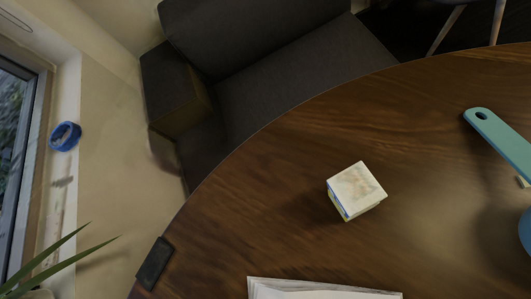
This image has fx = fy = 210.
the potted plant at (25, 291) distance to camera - 0.35 meters
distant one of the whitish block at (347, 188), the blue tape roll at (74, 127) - The blue tape roll
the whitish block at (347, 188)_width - 0.03 meters
